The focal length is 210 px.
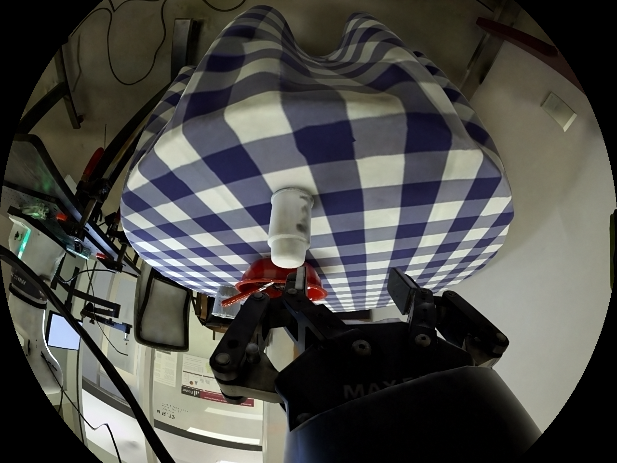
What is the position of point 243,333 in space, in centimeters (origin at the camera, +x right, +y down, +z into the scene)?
(-2.8, 4.3, 8.1)

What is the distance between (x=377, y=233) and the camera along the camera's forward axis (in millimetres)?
281

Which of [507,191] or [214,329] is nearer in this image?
[507,191]

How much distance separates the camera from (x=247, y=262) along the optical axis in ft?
1.265

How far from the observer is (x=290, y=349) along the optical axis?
158.0 centimetres

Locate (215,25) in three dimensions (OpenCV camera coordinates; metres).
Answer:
(-0.342, -0.760, 0.467)

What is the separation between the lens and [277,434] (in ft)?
3.849

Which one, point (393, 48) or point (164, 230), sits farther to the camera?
point (164, 230)

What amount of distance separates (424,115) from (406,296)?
13.8 centimetres

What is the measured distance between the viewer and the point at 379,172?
0.602ft

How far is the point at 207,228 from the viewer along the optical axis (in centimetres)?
27.9

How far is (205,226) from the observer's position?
0.276 m

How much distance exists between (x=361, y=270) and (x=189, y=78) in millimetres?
631

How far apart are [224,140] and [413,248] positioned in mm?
310

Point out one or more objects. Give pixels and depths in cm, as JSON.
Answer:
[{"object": "white cup-shaped container", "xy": [294, 213], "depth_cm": 19.0}, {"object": "red-handled spoon", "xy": [245, 293], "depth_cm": 36.9}]

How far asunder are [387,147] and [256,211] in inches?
6.24

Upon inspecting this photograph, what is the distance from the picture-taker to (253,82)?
5.60 inches

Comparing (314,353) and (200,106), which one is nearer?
(314,353)
